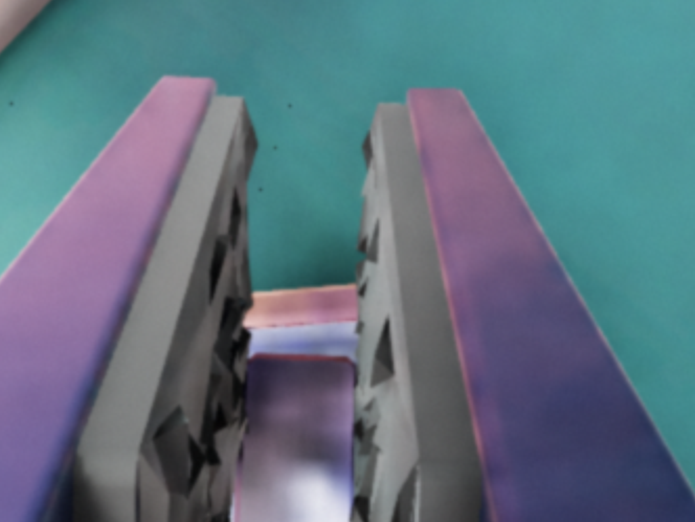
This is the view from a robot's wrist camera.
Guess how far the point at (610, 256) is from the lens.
Looking through the camera, the point at (610, 256) is about 4.8 inches away.

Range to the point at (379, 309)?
Along the camera's viewing axis, the point at (379, 309) is 2.5 inches out.

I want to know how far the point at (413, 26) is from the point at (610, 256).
Measured point to point, the point at (413, 26) and the point at (610, 256) are 1.2 inches apart.

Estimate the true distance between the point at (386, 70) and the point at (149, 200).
Between the point at (386, 70) and the point at (149, 200), the distance is 2.6 inches.

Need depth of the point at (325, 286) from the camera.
The estimated depth of the point at (325, 286) from the camera is 4.7 inches.

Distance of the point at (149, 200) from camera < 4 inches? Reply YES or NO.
YES

